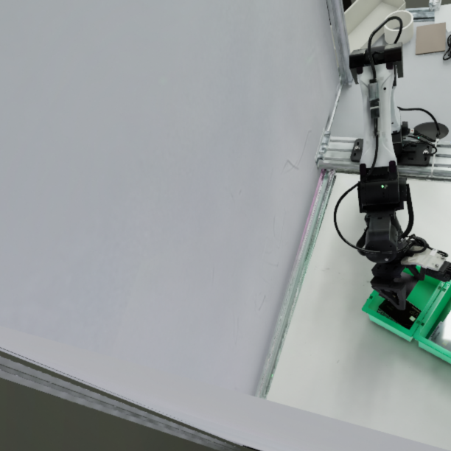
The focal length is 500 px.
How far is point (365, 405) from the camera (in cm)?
108.1
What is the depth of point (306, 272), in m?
1.26
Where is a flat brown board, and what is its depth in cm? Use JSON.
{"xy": [434, 36], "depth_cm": 142.5}
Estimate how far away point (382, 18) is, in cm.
151.5
